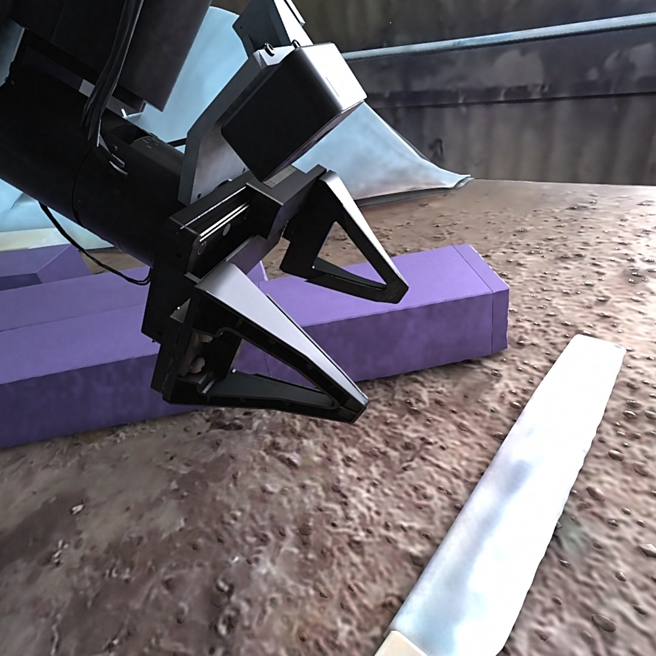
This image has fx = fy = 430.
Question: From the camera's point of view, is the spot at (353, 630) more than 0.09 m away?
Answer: Yes.

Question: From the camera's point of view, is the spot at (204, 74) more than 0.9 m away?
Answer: No.

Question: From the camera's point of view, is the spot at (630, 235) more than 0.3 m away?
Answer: Yes.

